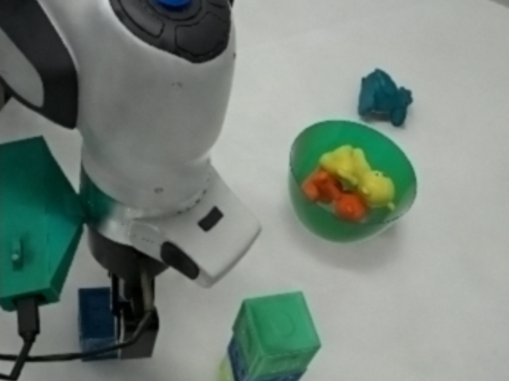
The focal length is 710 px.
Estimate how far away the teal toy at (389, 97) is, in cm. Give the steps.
Physical size ≈ 7.0 cm
Edge pixels: (360, 89), (409, 104)
Size in the image = √((409 - 360)² + (104 - 89)²) = 51 px
Distance from the camera = focal length · physical size / size in the image = 710 · 7.0 / 51 = 97.5 cm
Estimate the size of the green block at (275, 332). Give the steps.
Physical size ≈ 7.2 cm
Edge pixels: (268, 295), (283, 374)
Size in the image = √((283 - 268)² + (374 - 295)²) = 80 px
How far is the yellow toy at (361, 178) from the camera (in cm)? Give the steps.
Physical size ≈ 9.7 cm
Edge pixels: (334, 151), (392, 210)
Size in the image = √((392 - 334)² + (210 - 151)²) = 83 px
Distance from the camera = focal length · physical size / size in the image = 710 · 9.7 / 83 = 83.0 cm
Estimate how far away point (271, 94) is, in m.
0.969
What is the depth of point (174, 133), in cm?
40.4
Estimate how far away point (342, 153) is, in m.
0.839
